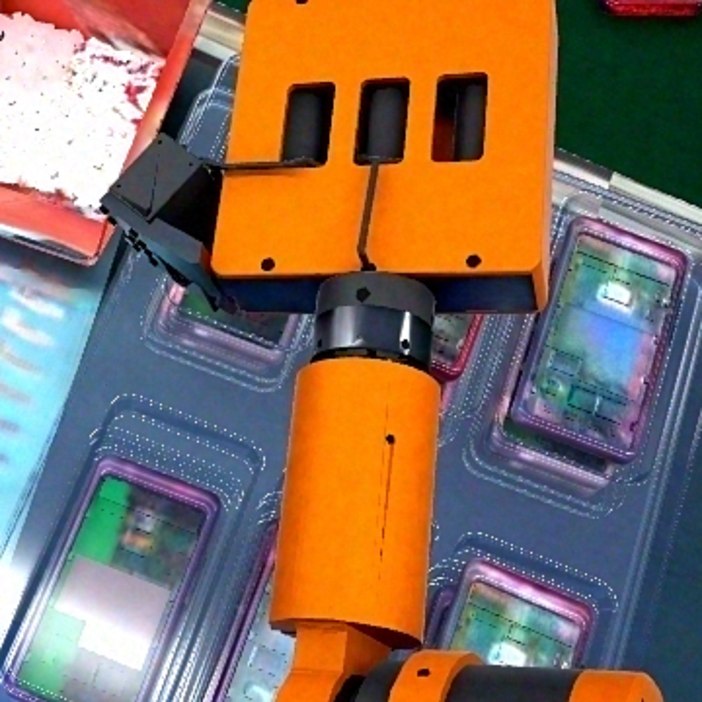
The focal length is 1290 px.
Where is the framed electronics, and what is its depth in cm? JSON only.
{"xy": [609, 309], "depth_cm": 65.5}
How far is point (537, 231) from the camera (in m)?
0.434
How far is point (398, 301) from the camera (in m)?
0.440
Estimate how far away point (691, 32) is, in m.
0.775
